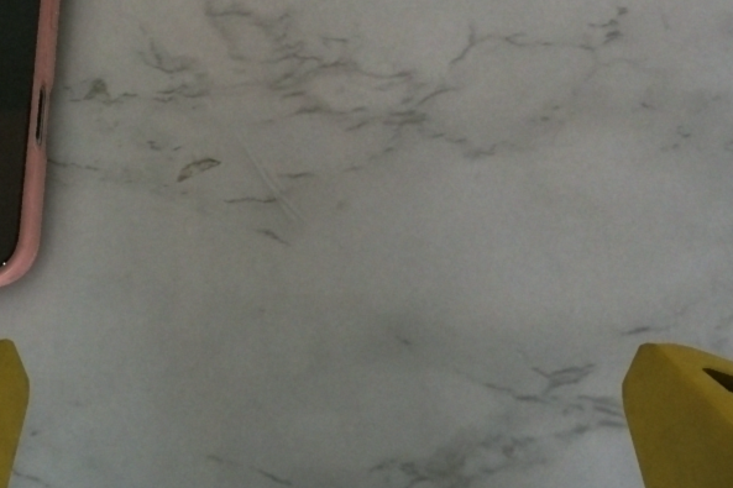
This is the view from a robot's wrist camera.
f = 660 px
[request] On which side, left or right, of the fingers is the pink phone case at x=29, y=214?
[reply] left
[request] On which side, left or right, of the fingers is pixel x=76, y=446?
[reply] left
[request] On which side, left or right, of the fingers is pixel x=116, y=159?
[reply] left
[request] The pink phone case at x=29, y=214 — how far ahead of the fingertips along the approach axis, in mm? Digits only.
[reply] 89
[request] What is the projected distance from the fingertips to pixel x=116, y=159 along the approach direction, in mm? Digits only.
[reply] 111
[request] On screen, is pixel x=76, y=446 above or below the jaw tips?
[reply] below
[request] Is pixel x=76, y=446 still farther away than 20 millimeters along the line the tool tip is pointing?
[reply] yes
